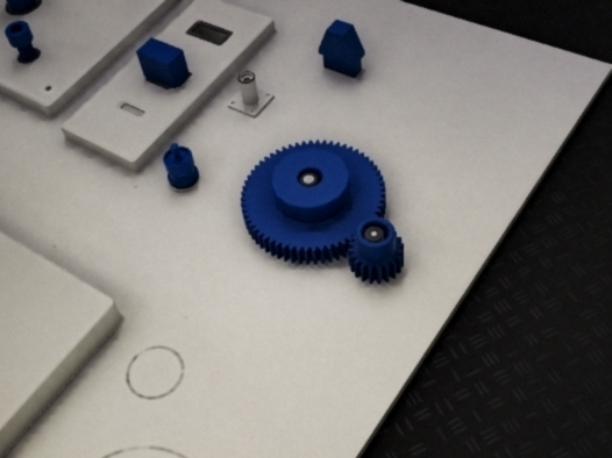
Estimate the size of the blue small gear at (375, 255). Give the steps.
Actual size ≈ 2.6 cm
Edges: (375, 217), (375, 280)
Size in pixels = 280 − 217 = 63 px
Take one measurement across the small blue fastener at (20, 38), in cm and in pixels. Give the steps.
Actual size ≈ 2.1 cm
Edges: (12, 22), (31, 59)
Size in pixels = √((31 − 12)² + (59 − 22)²) = 42 px
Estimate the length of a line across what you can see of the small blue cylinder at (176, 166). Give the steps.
Actual size ≈ 1.3 cm
Edges: (166, 170), (194, 161)
Size in pixels = √((194 − 166)² + (170 − 161)²) = 29 px
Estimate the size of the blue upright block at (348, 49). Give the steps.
Actual size ≈ 2.2 cm
Edges: (322, 40), (364, 55)
Size in pixels = √((364 − 322)² + (55 − 40)²) = 45 px
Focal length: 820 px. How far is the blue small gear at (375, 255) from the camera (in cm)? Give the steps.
Depth = focal length × actual size ÷ size in pixels = 820 × 2.6 ÷ 63 = 33.8 cm
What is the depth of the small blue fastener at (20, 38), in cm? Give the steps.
Depth = focal length × actual size ÷ size in pixels = 820 × 2.1 ÷ 42 = 41.0 cm
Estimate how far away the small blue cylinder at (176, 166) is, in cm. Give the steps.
Depth = focal length × actual size ÷ size in pixels = 820 × 1.3 ÷ 29 = 36.8 cm
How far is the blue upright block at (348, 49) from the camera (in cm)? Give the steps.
Depth = focal length × actual size ÷ size in pixels = 820 × 2.2 ÷ 45 = 40.1 cm
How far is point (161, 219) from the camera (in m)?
0.371
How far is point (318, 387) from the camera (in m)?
0.309
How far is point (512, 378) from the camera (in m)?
0.305
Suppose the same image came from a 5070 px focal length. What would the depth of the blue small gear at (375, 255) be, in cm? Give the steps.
Depth = focal length × actual size ÷ size in pixels = 5070 × 2.6 ÷ 63 = 209.2 cm
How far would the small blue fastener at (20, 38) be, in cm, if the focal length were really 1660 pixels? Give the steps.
Depth = focal length × actual size ÷ size in pixels = 1660 × 2.1 ÷ 42 = 83.0 cm
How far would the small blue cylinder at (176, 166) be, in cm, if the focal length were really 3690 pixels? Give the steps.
Depth = focal length × actual size ÷ size in pixels = 3690 × 1.3 ÷ 29 = 165.4 cm
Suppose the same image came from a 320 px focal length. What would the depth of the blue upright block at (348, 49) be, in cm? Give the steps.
Depth = focal length × actual size ÷ size in pixels = 320 × 2.2 ÷ 45 = 15.6 cm
